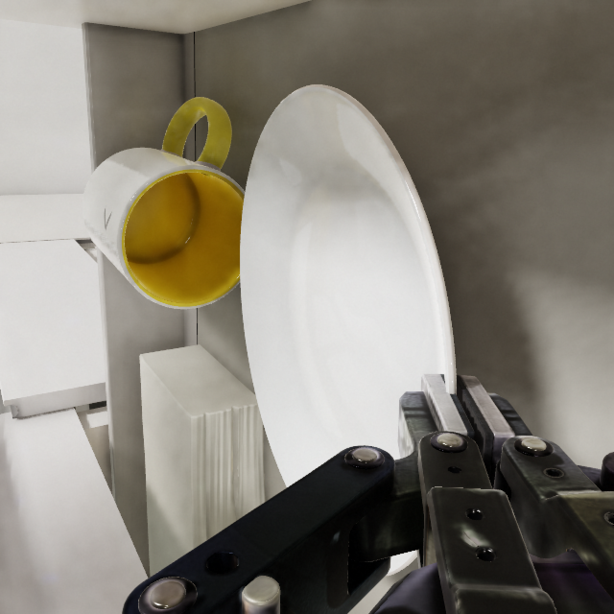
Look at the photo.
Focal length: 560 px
approach-axis distance from the gripper tips to the white mug (cm) ... 25.3
the white mug horizontal side vs hand ... left
Cam view up-or-down from the tool axis for the white mug ... up
